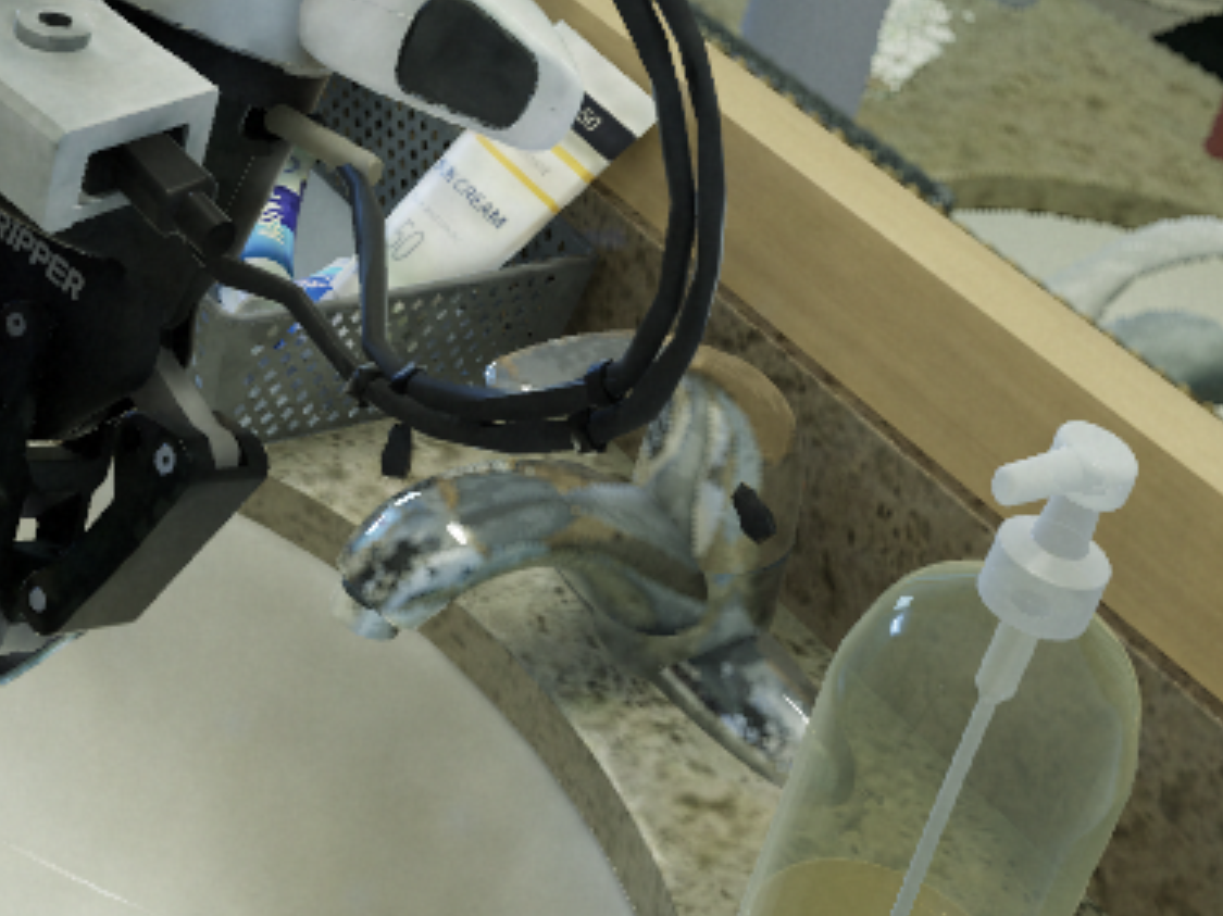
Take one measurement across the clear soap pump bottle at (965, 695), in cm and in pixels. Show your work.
Real size ≈ 7.6 cm
Endpoints: (838, 649), (1137, 759)
Size in the image = √((1137 − 838)² + (759 − 649)²) = 319 px
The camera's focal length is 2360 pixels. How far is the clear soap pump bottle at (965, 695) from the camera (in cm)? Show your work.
Distance from the camera = focal length × real size / size in the image = 2360 × 7.6 / 319 = 56.2 cm
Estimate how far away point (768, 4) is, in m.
0.77
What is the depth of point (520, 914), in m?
0.71
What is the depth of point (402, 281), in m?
0.79
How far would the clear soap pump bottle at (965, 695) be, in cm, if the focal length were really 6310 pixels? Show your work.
Distance from the camera = focal length × real size / size in the image = 6310 × 7.6 / 319 = 150.3 cm
